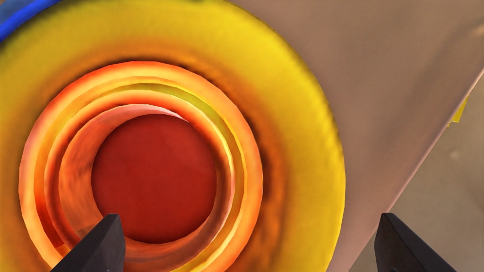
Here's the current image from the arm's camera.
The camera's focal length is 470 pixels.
the spot at <409, 2> lateral displacement from the fingertips:
Right: 71mm.
the spot at <264, 85> offset from gripper (L/R):
Right: 5mm.
Euclidean distance to the spot at <64, 113> from fingertips:
71mm.
approach-axis distance from the fingertips to the spot at <409, 2>:
110mm.
lens-to-spot at <264, 85> distance:
152mm.
